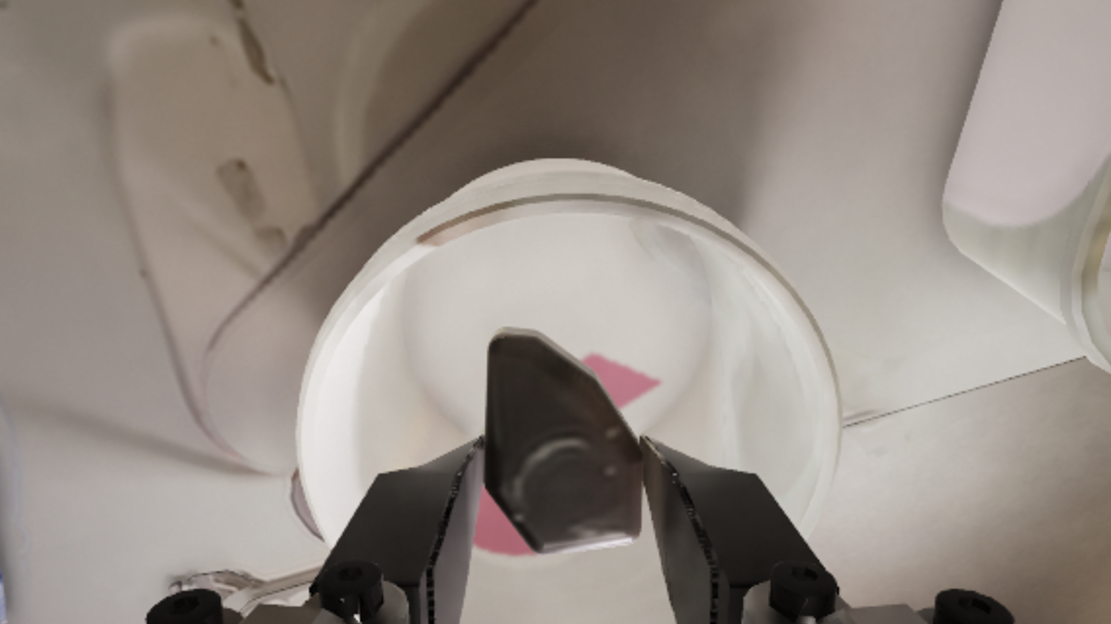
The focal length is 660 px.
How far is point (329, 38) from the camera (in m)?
0.157
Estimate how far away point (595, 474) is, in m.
0.117
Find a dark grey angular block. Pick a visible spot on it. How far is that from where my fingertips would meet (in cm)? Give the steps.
Where the fingertips would meet: pixel (562, 447), depth ≈ 12.7 cm
Dark grey angular block: pixel (591, 476), depth ≈ 11.7 cm
Ahead = object depth - fingertip depth = 11.7 - 12.7 = -1.0 cm
Right of the fingertips ≈ 0.5 cm
Down from the fingertips ≈ 0.3 cm
Distance = sqrt(ahead^2 + right^2 + down^2) = sqrt((-1.0)^2 + 0.5^2 + 0.3^2) = 1.2 cm
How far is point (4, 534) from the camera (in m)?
0.205
